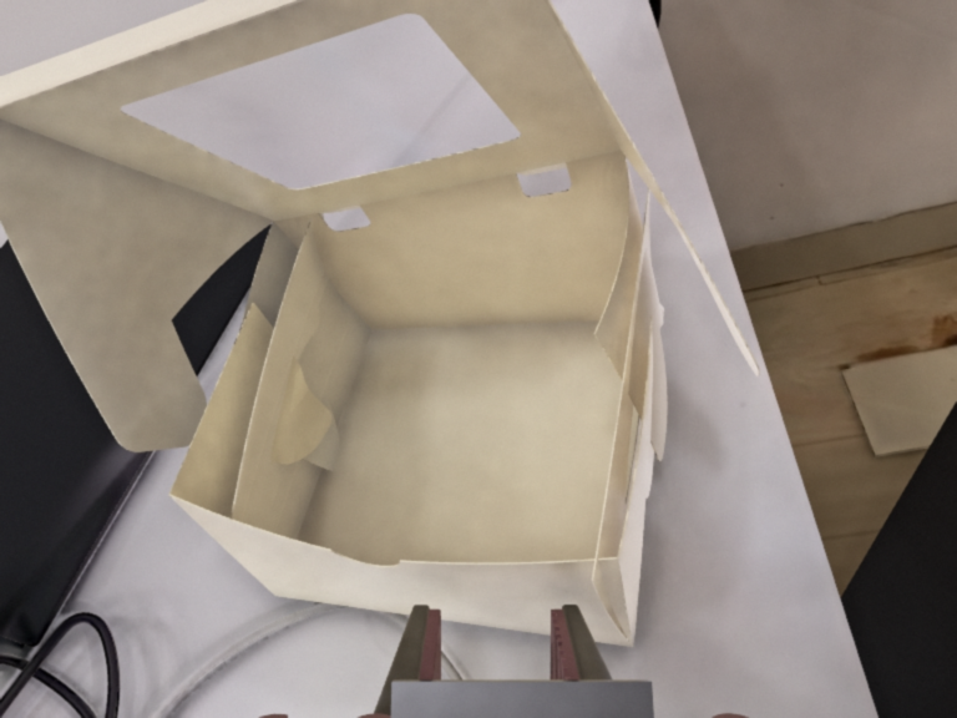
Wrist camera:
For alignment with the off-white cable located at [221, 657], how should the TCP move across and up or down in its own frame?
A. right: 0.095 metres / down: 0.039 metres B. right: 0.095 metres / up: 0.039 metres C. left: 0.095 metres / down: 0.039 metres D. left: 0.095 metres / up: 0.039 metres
C.
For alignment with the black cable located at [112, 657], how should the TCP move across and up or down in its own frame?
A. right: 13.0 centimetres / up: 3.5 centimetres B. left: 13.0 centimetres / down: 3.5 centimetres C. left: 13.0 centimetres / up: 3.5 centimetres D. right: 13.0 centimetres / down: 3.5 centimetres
B.
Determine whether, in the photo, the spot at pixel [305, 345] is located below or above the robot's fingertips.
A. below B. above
B.
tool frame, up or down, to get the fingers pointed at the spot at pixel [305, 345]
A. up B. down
A.
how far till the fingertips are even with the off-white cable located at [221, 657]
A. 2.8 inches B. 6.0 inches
A.
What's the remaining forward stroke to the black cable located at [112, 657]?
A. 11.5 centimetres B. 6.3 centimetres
B.
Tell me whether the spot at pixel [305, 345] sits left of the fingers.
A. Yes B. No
A.
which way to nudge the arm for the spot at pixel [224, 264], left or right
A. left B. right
A.
